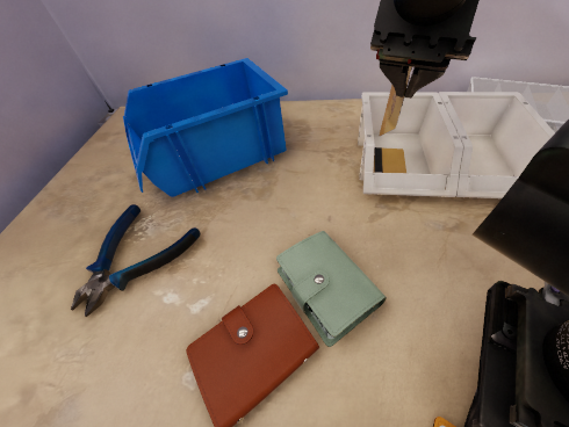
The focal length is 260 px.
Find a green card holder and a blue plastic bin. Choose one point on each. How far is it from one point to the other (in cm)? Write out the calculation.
Green card holder: pixel (307, 277), depth ~ 27.8 cm
Blue plastic bin: pixel (215, 124), depth ~ 36.6 cm
Gap across the image ~ 22.8 cm
Depth gap = 36.6 - 27.8 = 8.8 cm
Total distance = sqrt(gap across the image**2 + depth gap**2) = sqrt(22.8**2 + 8.8**2) = 24.4 cm
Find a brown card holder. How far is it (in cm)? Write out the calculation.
Position in the image: (268, 325)
Edges: (220, 322), (271, 391)
Size in pixels = sqrt((271 - 220)**2 + (391 - 322)**2) = 86 px
True size ~ 8.0 cm
Distance from the camera = focal length * true size / size in pixels = 260 * 8.0 / 86 = 24.2 cm
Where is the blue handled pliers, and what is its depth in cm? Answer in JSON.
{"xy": [96, 283], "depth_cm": 30.5}
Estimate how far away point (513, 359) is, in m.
0.18
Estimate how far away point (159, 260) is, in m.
0.32
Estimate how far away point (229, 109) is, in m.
0.35
